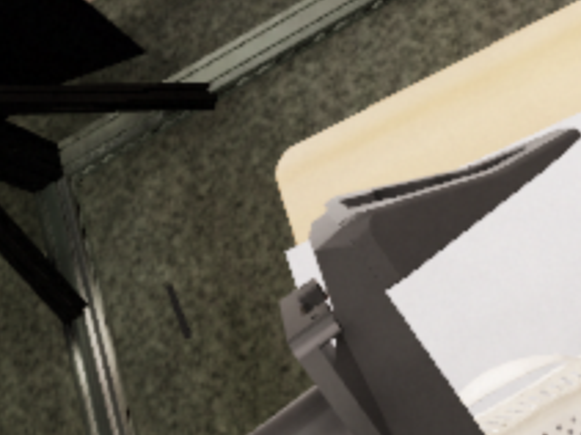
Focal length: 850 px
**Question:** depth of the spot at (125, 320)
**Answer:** 1.66 metres.

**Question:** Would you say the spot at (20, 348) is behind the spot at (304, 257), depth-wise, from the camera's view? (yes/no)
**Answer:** Yes.

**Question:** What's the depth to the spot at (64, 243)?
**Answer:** 1.72 metres.

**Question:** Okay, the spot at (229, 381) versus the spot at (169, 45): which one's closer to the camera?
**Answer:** The spot at (229, 381).

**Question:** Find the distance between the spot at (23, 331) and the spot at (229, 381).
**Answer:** 0.48 metres.

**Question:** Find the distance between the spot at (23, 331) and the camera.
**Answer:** 1.76 metres.

